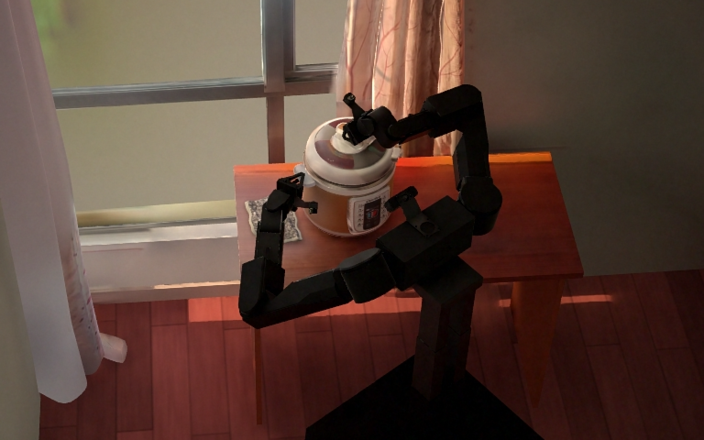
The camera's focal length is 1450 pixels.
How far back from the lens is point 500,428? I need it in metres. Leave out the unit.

4.54

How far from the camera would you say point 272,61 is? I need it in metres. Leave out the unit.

4.55

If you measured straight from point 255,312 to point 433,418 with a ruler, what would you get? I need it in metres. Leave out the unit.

0.67

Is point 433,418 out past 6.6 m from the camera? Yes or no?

No.

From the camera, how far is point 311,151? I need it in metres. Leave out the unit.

4.28

